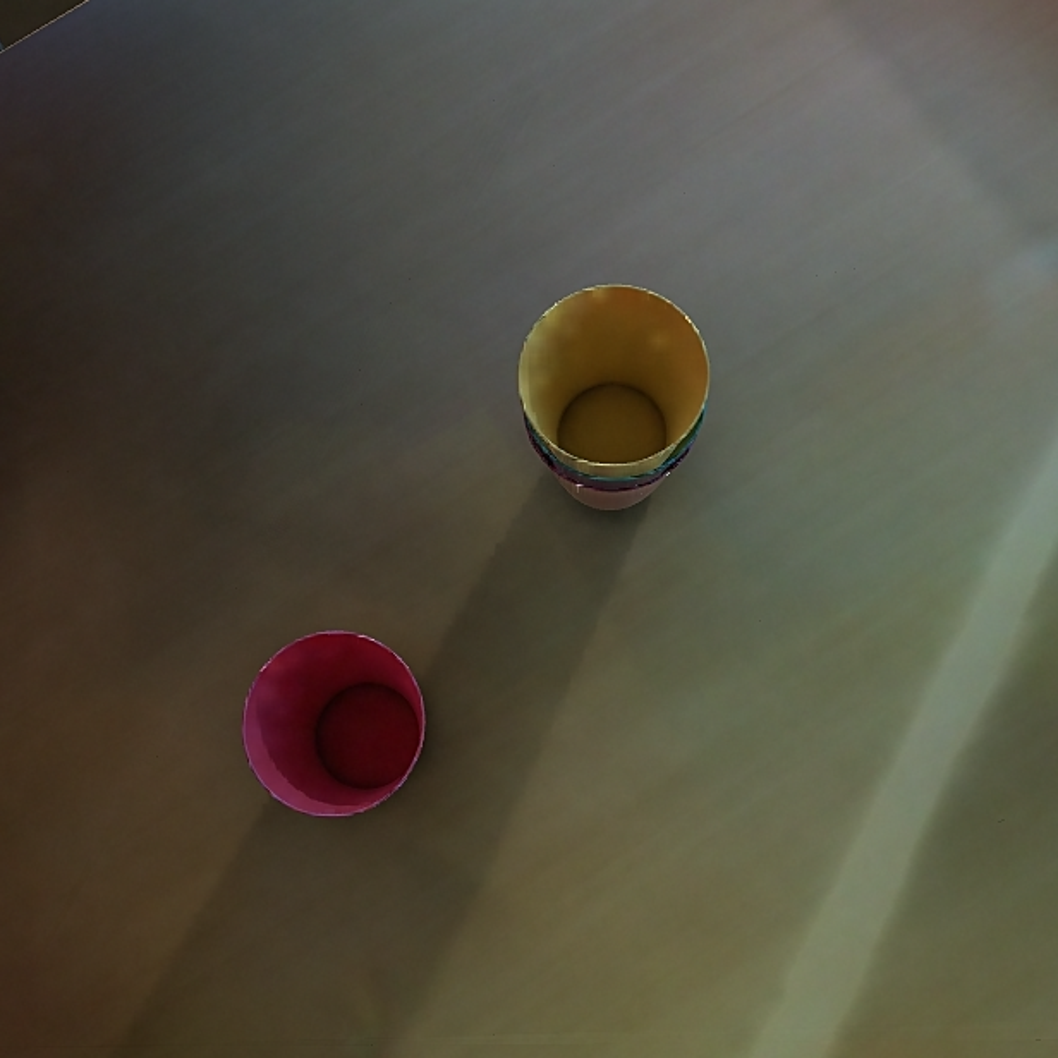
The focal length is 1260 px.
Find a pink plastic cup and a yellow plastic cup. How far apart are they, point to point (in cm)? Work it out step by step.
Pink plastic cup: pixel (322, 718), depth ≈ 59.8 cm
Yellow plastic cup: pixel (641, 363), depth ≈ 55.7 cm
Difference in the image plane ≈ 22.0 cm
Depth difference = 59.8 − 55.7 = 4.1 cm
Straight-line distance = √(difference in the image plane² + depth difference²) = √(22.0² + 4.1²) = 22.4 cm
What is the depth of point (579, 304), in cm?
51.3
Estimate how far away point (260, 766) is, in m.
0.52
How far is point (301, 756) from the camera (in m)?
0.57
